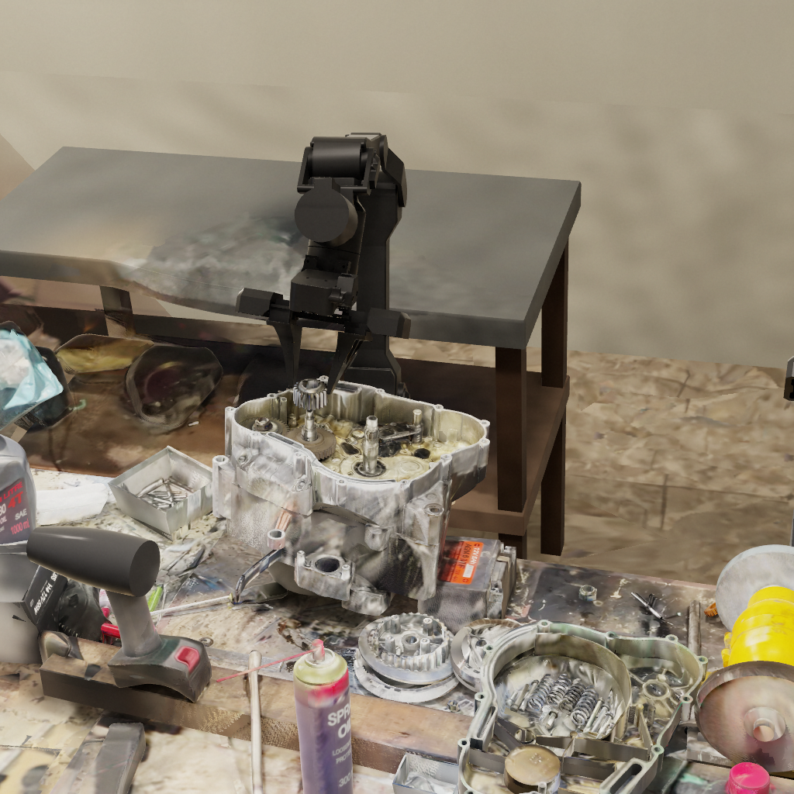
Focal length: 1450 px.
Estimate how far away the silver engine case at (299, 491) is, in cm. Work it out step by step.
Real size ≈ 27.5 cm
Edges: (212, 483), (451, 507)
Apparent size = √((451 − 212)² + (507 − 483)²) = 240 px
Distance = focal length × real size ÷ apparent size = 1450 × 27.5 ÷ 240 = 166.1 cm
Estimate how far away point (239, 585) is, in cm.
156.3
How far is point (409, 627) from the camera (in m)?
1.611
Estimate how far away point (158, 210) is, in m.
2.787
